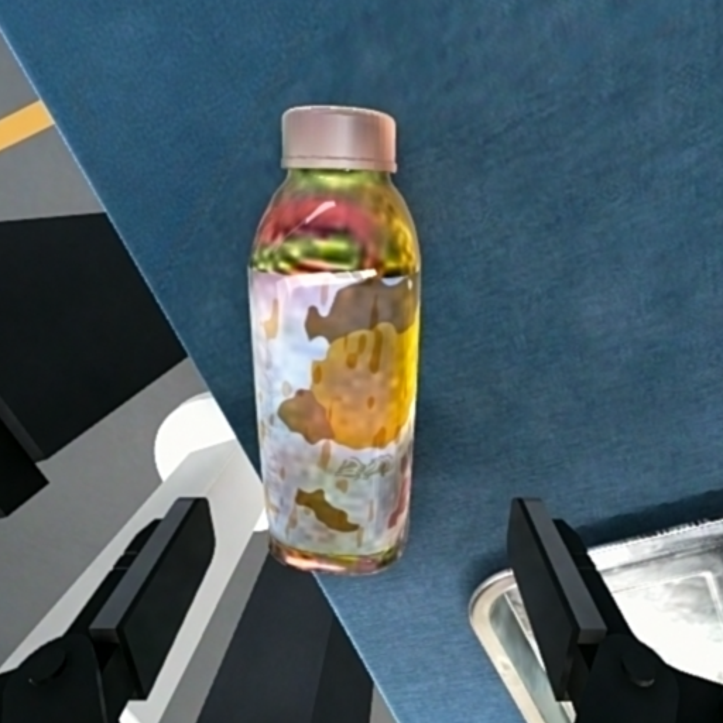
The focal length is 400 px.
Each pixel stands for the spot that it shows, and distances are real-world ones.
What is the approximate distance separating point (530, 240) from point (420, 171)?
0.05m

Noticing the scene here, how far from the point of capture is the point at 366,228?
0.12 meters

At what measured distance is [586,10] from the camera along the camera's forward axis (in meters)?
0.12

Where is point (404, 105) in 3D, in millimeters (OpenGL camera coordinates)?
(17, 99, -145)

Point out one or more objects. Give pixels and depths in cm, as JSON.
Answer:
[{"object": "drink bottle", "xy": [325, 520], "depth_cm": 15.6}]

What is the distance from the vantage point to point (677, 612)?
0.23m

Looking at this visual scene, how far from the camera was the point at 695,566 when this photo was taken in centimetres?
21.4

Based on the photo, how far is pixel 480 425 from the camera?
7.84 inches

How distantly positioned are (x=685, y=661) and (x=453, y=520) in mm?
175

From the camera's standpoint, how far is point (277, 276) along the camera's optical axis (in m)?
0.12

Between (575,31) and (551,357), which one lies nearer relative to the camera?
(575,31)

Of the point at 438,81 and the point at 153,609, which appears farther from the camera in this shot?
the point at 438,81

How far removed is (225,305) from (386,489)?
112mm

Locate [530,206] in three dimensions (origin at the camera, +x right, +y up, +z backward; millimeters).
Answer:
(69, 64, -153)

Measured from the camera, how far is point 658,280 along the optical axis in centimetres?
15.7

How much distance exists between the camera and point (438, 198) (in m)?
0.16

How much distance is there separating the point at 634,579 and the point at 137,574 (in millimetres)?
252

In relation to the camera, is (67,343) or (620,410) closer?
(620,410)
